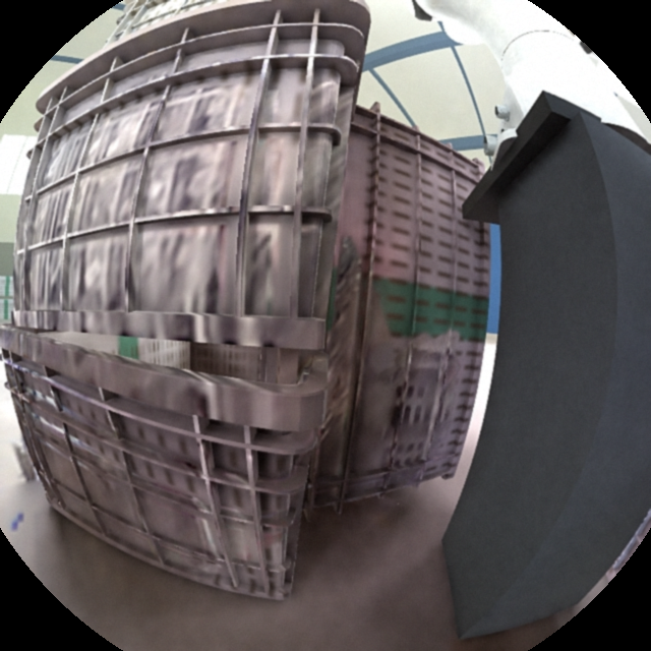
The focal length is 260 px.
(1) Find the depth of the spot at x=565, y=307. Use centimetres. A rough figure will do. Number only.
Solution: 11
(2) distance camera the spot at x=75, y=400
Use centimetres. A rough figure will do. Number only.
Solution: 13
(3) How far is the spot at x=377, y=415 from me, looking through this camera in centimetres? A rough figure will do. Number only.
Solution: 27
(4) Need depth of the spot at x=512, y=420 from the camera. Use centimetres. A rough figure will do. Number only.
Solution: 16
